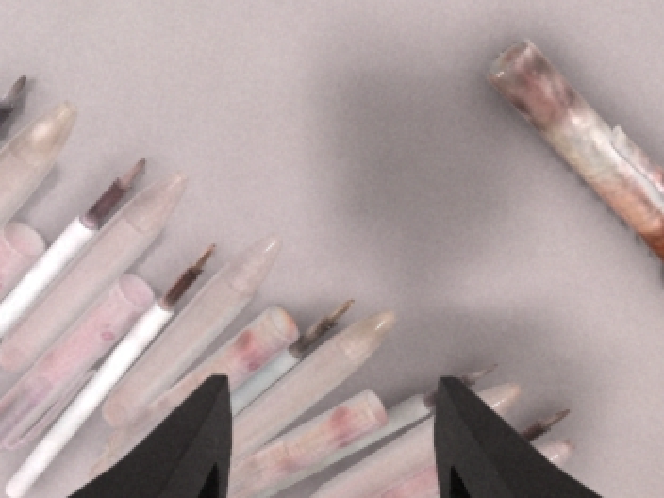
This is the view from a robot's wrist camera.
Does the extended centerline of the gripper come within 5 cm of the pen barrel at x=325, y=361?

Yes

How far away is the spot at pixel x=517, y=187 from the hand's fingertips? Reply in plain English.

It measures 7.2 cm.

After a 6 cm push forward along its pointing axis, is the end effector still shy of the pen barrel at x=325, y=361?

No

